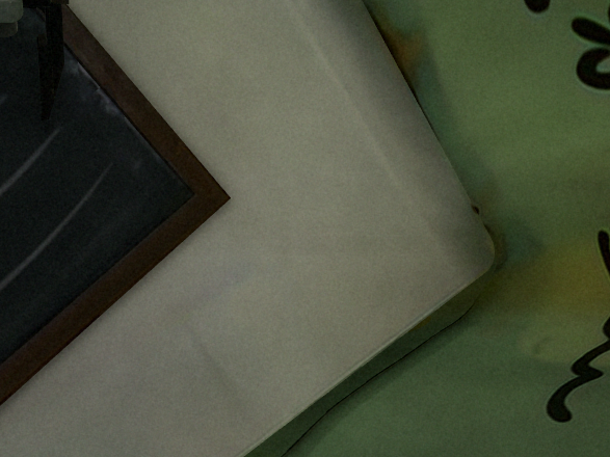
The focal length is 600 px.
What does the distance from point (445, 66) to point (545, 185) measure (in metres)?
0.15

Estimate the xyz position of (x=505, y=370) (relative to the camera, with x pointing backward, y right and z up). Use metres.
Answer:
(-0.503, 0.160, -0.117)

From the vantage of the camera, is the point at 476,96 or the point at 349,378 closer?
the point at 476,96

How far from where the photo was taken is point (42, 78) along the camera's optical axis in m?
0.38

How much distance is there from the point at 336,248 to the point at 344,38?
21.3 cm

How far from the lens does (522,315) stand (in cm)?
60.2

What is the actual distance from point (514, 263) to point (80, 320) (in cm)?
43.3

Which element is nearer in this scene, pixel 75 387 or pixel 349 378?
pixel 75 387

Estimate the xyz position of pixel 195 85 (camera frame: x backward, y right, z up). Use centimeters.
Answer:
(-55.2, -10.2, 12.9)

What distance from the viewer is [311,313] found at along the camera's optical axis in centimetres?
56.5

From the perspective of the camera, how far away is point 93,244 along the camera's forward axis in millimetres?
485

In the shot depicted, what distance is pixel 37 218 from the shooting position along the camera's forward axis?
46.9 cm

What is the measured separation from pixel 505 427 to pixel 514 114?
0.928 ft

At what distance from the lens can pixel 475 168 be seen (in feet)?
2.12

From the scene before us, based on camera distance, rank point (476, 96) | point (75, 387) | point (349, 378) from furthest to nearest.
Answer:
1. point (349, 378)
2. point (476, 96)
3. point (75, 387)

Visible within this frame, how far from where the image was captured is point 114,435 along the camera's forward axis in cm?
46.9

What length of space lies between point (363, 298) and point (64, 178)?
0.30m

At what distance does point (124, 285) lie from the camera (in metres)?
0.49

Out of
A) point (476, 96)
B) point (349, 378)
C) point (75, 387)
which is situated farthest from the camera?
point (349, 378)

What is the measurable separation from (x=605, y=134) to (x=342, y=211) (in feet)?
0.73

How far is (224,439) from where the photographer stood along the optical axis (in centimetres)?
50.9

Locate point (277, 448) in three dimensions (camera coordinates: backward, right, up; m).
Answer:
(-0.581, -0.028, -0.219)
